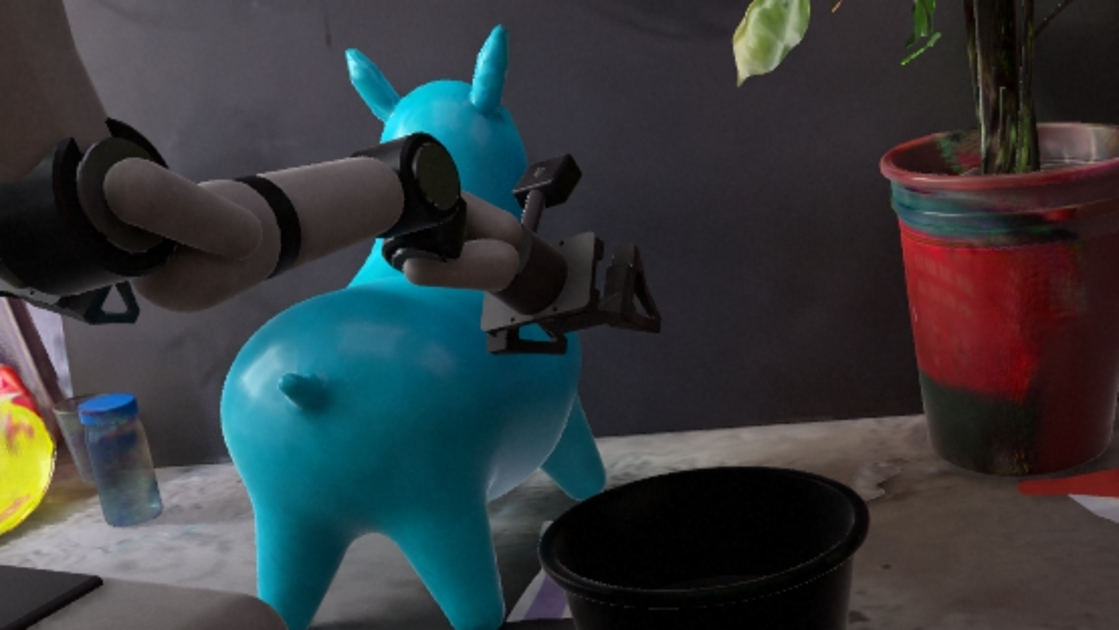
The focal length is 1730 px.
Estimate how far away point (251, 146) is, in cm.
194.3
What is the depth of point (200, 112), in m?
1.94
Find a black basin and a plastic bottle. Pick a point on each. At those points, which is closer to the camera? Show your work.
Black basin: at (722, 588), depth ≈ 118.8 cm
Plastic bottle: at (132, 487), depth ≈ 182.9 cm
Depths: 118.8 < 182.9
Closer: black basin
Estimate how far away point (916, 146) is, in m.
1.79
